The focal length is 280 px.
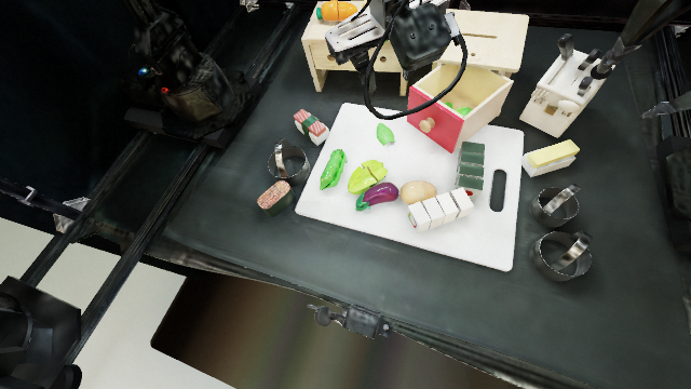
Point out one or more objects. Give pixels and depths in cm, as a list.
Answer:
- small metal container [552,205]: 41.1 cm
- beige potato toy [407,192]: 45.5 cm

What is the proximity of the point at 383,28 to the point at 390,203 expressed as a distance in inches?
10.58

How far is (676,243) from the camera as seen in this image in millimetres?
395

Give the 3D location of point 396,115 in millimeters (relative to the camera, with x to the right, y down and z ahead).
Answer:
(51, -80, 285)

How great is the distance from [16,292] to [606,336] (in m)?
0.914

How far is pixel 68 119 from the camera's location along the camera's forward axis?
53.2cm

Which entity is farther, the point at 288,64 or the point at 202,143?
the point at 288,64

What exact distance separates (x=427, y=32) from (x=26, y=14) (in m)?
0.672

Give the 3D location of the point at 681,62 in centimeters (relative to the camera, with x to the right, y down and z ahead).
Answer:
(64.4, -25.3, 54.4)

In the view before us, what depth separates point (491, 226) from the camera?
1.485 feet

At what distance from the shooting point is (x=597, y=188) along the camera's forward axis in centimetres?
46.8

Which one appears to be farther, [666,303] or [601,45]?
[601,45]

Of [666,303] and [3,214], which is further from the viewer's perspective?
[3,214]

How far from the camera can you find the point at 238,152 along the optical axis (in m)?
0.606

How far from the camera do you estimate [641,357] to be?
358 mm

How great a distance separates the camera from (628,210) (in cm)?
44.5

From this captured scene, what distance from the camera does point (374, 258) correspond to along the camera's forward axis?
1.513 ft

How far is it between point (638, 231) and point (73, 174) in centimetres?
98.6
